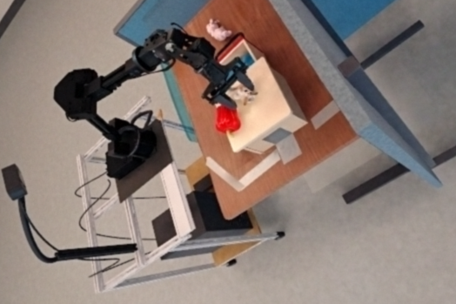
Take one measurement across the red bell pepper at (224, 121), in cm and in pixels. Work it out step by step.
Physical span ≈ 4.9 cm
Edges: (215, 121), (239, 121)
Span in the image = 239 - 215 = 24 px
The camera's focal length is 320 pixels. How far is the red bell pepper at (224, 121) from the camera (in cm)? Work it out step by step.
Distance from the camera = focal length · physical span / span in the image = 320 · 4.9 / 24 = 65.3 cm
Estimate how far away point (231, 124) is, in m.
0.634
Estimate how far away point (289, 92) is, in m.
0.708
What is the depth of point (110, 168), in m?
0.990
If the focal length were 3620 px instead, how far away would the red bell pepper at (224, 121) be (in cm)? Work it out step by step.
Distance from the camera = focal length · physical span / span in the image = 3620 · 4.9 / 24 = 739.1 cm
